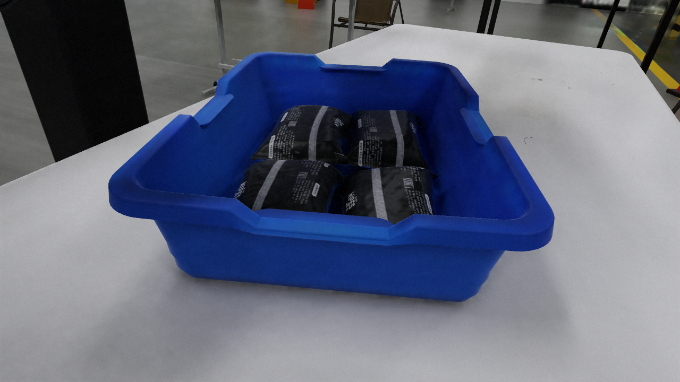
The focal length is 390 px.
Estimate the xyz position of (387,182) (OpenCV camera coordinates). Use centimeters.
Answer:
(3.5, -0.7, 29.2)

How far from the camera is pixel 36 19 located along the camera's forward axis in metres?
0.679

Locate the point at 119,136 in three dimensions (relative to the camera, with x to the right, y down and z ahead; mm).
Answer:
(-242, -60, 426)

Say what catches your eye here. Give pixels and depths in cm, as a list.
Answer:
- black packet (330,125): 38.3 cm

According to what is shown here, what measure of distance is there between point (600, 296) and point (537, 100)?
1.388 feet

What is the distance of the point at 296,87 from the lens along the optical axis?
460mm

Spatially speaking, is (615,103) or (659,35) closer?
(615,103)

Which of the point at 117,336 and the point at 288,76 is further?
the point at 288,76

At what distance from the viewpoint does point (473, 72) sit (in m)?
0.715

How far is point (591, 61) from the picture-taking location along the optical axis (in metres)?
0.839

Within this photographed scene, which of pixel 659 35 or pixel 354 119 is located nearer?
pixel 354 119

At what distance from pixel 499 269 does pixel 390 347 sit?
108 mm

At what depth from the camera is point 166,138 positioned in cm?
24.9

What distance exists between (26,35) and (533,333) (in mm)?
917

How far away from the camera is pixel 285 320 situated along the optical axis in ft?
0.754

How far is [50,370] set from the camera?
19.7 cm

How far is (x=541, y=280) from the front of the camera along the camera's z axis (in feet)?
0.877

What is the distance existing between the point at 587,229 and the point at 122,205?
33.8 centimetres
